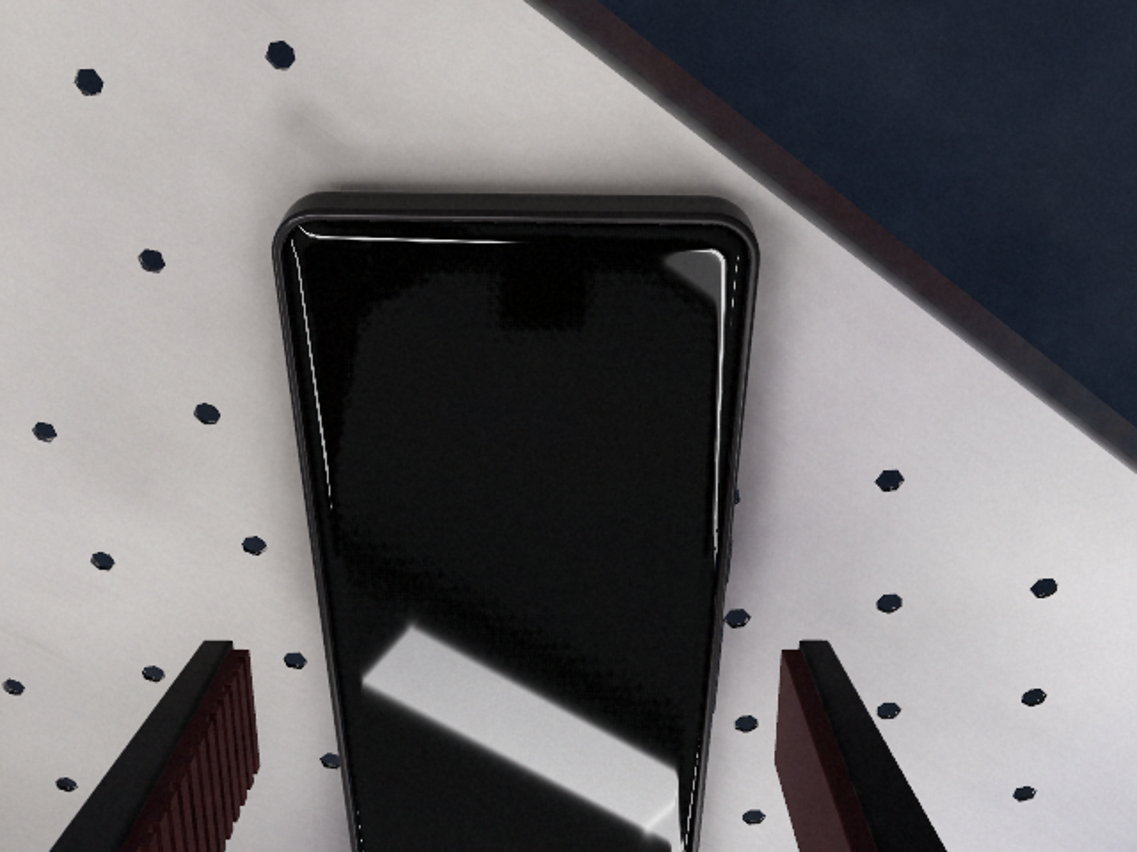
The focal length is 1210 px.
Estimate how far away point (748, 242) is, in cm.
17.4
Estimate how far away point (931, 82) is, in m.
0.896
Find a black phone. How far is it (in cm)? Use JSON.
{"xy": [528, 457], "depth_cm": 19.4}
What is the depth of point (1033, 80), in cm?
89.5
